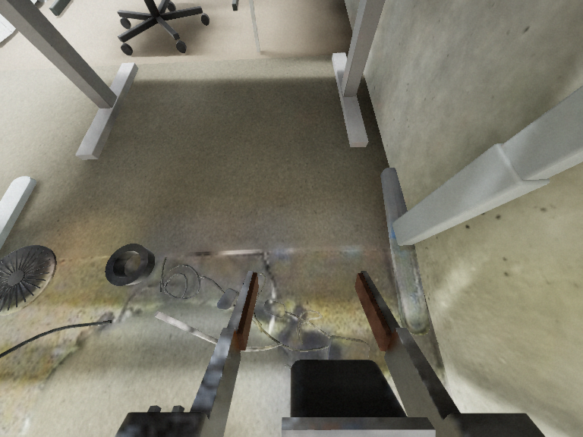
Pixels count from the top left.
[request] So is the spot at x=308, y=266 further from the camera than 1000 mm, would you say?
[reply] no
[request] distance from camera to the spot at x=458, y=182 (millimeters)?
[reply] 370 mm
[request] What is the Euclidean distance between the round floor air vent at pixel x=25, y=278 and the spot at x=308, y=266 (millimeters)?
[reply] 914 mm
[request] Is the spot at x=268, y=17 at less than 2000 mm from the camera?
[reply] yes
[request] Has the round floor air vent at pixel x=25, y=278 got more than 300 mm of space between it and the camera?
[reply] yes
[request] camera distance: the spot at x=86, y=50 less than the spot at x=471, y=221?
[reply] no
